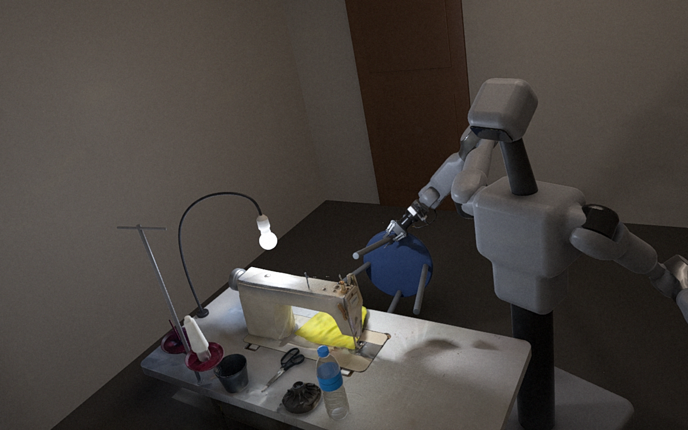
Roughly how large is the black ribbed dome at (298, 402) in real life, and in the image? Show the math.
Actual span ≈ 10.1 cm
Edges: (292, 413), (310, 383)
Span in the image = sqrt((310 - 292)^2 + (413 - 383)^2) = 35 px
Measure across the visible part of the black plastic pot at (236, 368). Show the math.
Actual span ≈ 11.6 cm
Edges: (224, 357), (245, 387)
Span in the image = sqrt((245 - 224)^2 + (387 - 357)^2) = 37 px
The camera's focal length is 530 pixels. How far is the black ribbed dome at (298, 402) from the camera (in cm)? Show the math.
Depth = focal length * actual span / span in the image = 530 * 10.1 / 35 = 152.9 cm
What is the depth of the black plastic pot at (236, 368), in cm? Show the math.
Depth = focal length * actual span / span in the image = 530 * 11.6 / 37 = 166.2 cm
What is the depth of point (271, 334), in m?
1.815
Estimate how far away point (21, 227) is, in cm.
256.5
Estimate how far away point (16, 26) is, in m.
2.474
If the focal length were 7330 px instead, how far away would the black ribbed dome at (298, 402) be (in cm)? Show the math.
Depth = focal length * actual span / span in the image = 7330 * 10.1 / 35 = 2115.2 cm
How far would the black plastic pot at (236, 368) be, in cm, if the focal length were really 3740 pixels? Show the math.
Depth = focal length * actual span / span in the image = 3740 * 11.6 / 37 = 1172.5 cm
